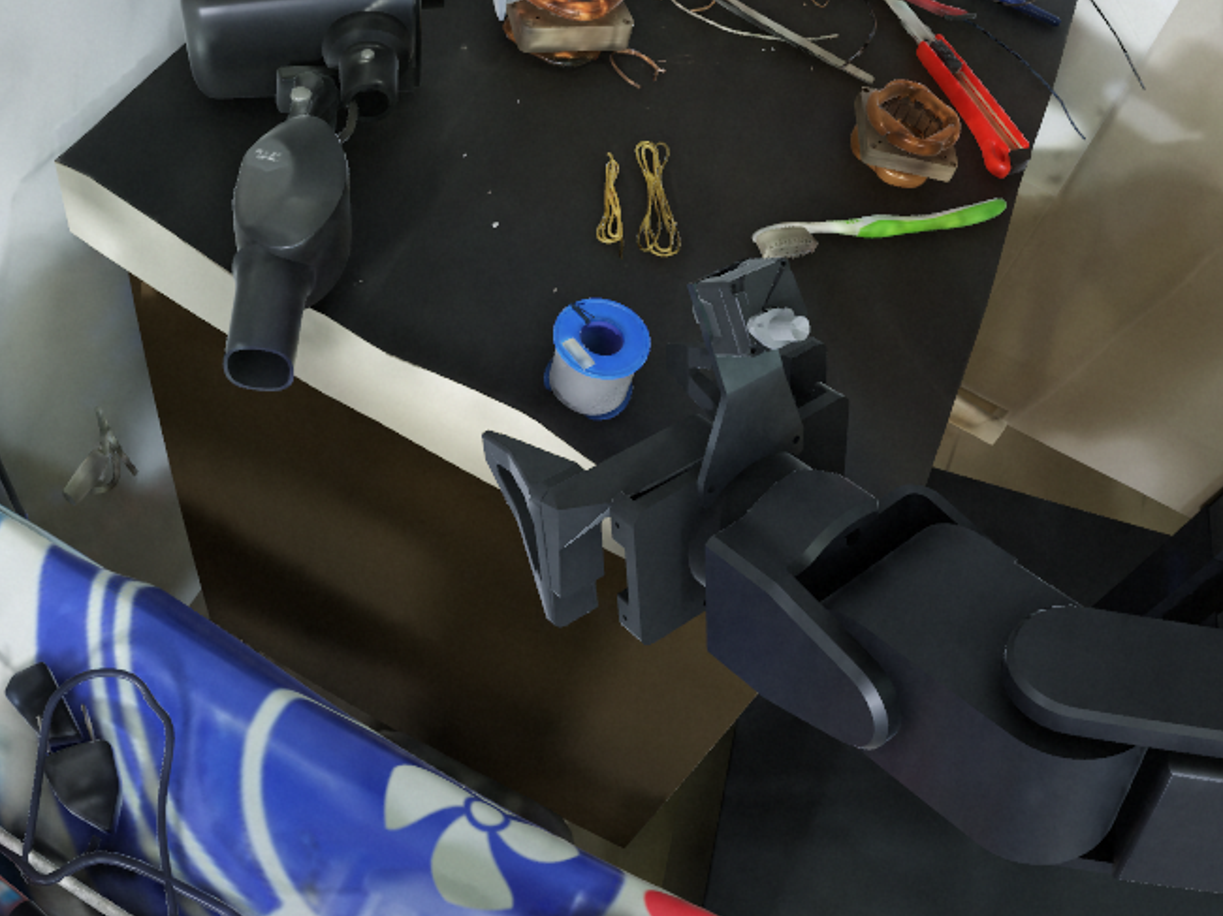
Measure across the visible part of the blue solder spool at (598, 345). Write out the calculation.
Physical size ≈ 5.9 cm
Edges: (572, 409), (616, 303)
Apparent size = √((616 - 572)² + (409 - 303)²) = 115 px
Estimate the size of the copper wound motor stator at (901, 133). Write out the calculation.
Physical size ≈ 7.3 cm
Edges: (852, 130), (959, 137)
Apparent size = √((959 - 852)² + (137 - 130)²) = 107 px
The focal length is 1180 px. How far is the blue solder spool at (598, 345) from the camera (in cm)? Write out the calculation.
Distance from the camera = focal length × physical size / apparent size = 1180 × 5.9 / 115 = 60.5 cm
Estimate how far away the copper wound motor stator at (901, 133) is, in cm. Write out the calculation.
Distance from the camera = focal length × physical size / apparent size = 1180 × 7.3 / 107 = 80.5 cm
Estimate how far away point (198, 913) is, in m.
0.437
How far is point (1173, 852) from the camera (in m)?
0.307
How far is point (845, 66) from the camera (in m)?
0.838
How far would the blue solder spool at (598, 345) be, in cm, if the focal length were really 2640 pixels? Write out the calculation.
Distance from the camera = focal length × physical size / apparent size = 2640 × 5.9 / 115 = 135.4 cm
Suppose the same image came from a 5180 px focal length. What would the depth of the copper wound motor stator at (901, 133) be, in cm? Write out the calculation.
Distance from the camera = focal length × physical size / apparent size = 5180 × 7.3 / 107 = 353.4 cm
